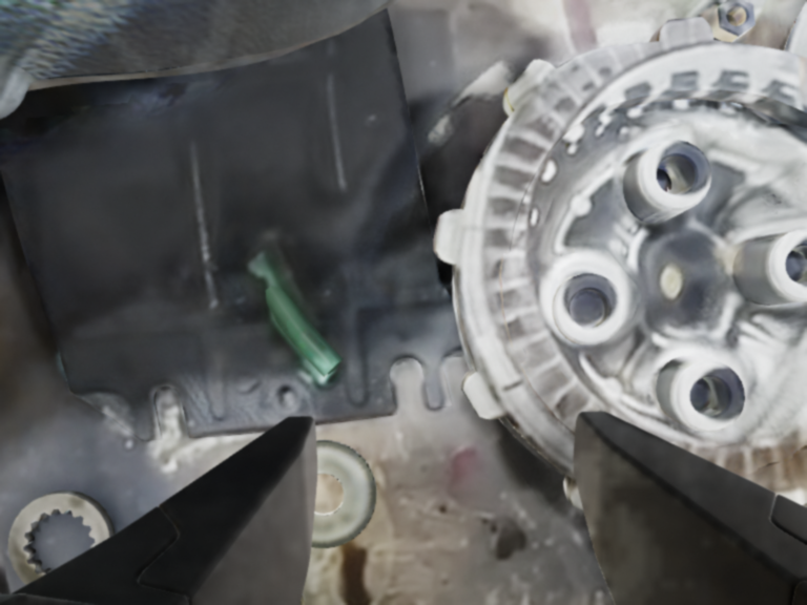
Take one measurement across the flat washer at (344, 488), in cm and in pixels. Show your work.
Actual size ≈ 2.6 cm
Opposite edges: (342, 543), (347, 446)
Size in pixels = √((347 - 342)² + (543 - 446)²) = 97 px
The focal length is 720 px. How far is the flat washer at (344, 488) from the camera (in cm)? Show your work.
Depth = focal length × actual size / size in pixels = 720 × 2.6 / 97 = 19.3 cm
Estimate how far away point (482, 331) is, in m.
0.167
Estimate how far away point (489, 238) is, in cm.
16.6
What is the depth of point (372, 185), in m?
0.191
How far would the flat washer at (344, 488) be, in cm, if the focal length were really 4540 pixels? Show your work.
Depth = focal length × actual size / size in pixels = 4540 × 2.6 / 97 = 121.7 cm
